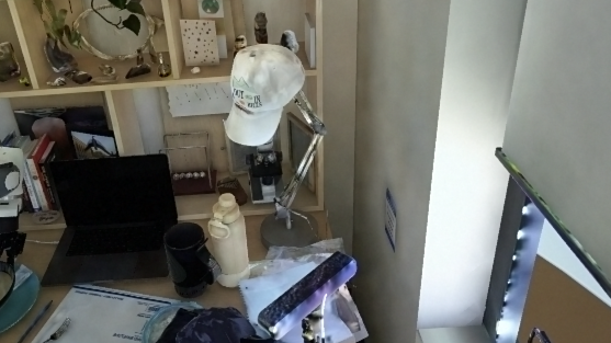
The black mug is approximately 12 centimeters in width.
Based on the photo, the length of the black mug is estimated at 20 centimeters.
Along the camera's viewing axis, the black mug is 140 centimeters out.
Seen from the camera, the black laptop lies at a depth of 165 centimeters.
